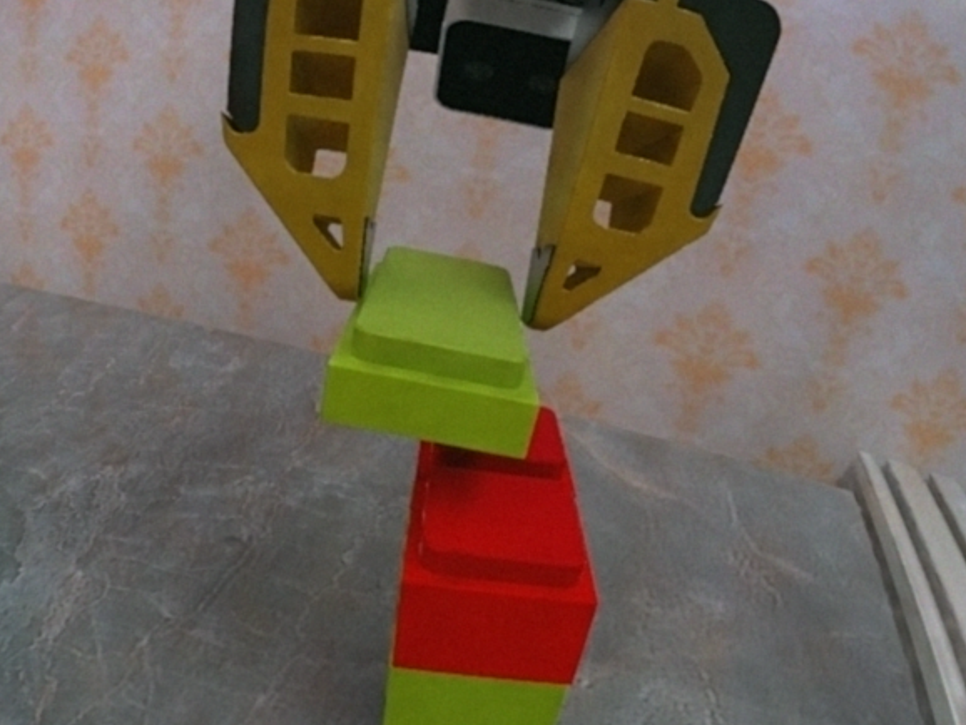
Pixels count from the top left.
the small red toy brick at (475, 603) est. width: 31 mm
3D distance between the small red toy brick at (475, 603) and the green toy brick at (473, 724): 29 mm
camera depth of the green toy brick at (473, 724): 131 mm
